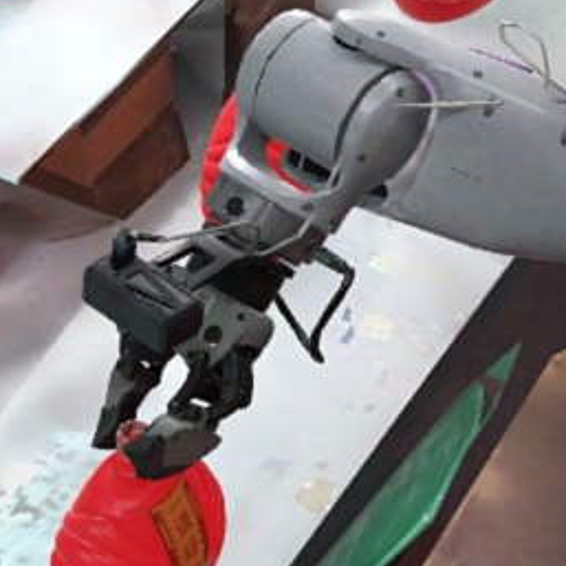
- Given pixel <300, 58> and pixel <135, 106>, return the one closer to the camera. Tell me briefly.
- Pixel <300, 58> is in front.
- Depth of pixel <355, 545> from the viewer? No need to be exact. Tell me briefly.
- 1.6 meters or so.
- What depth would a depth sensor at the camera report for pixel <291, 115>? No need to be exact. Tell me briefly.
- Pixel <291, 115> sits about 1.4 meters away.
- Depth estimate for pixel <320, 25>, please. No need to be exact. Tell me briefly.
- Around 1.5 meters.
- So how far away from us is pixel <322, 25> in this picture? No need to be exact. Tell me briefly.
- About 1.5 meters.
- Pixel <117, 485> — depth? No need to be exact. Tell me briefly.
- Roughly 1.5 meters.
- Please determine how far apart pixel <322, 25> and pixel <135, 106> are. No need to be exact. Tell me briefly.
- Approximately 0.4 meters.
